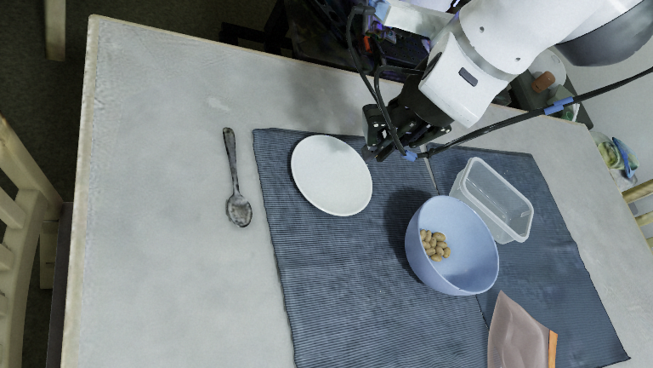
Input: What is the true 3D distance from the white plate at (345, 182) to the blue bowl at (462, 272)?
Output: about 22.9 centimetres
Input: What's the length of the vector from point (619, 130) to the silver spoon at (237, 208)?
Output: about 196.4 centimetres
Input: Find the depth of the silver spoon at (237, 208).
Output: about 56.6 centimetres
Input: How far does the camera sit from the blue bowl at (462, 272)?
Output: about 67.6 centimetres
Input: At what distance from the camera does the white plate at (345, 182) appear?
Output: about 66.9 centimetres
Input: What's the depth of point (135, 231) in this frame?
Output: about 49.4 centimetres
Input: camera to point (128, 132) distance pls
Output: about 54.7 centimetres
